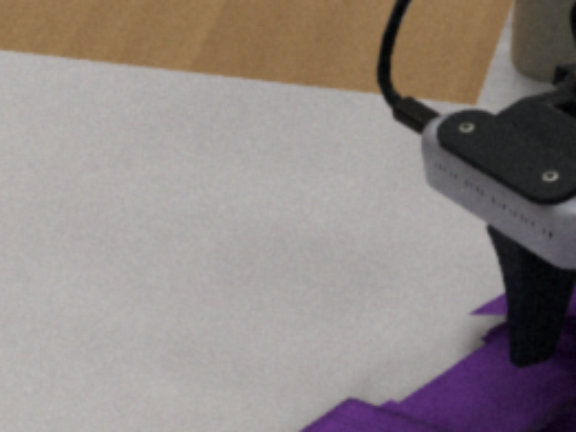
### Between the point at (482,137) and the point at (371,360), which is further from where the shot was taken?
point at (371,360)

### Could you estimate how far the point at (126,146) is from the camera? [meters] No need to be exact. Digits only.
1.02

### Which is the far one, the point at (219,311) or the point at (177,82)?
point at (177,82)

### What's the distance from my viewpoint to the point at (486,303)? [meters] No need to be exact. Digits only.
0.91

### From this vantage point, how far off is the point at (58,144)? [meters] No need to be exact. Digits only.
1.02

